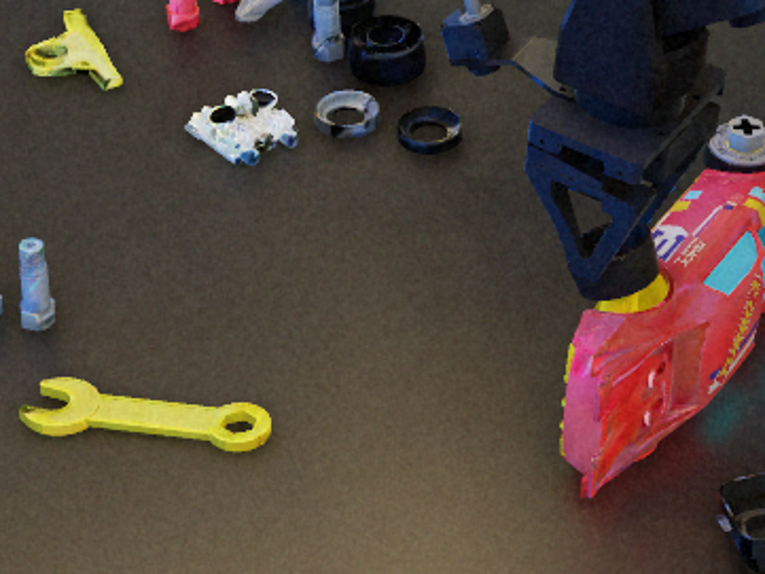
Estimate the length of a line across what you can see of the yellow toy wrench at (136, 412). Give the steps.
Real size ~ 11.4 cm
Opposite edges: (63, 406), (270, 424)
Apparent size = sqrt((270 - 63)**2 + (424 - 406)**2) = 208 px
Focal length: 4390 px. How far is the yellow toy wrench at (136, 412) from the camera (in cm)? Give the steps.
Depth = focal length * real size / apparent size = 4390 * 11.4 / 208 = 240.6 cm
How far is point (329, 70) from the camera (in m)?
2.668
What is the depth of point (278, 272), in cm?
249.7
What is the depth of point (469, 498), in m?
2.329
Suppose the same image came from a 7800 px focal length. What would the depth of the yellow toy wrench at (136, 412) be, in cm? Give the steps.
Depth = focal length * real size / apparent size = 7800 * 11.4 / 208 = 427.5 cm
